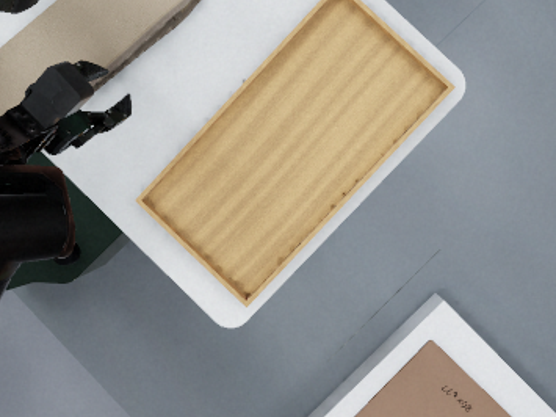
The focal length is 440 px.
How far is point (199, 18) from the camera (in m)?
0.758
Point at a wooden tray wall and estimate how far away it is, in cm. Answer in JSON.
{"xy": [412, 54], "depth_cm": 71.6}
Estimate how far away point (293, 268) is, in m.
0.749
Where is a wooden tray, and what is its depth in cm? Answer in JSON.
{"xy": [331, 123], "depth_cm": 73.9}
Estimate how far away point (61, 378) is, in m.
1.560
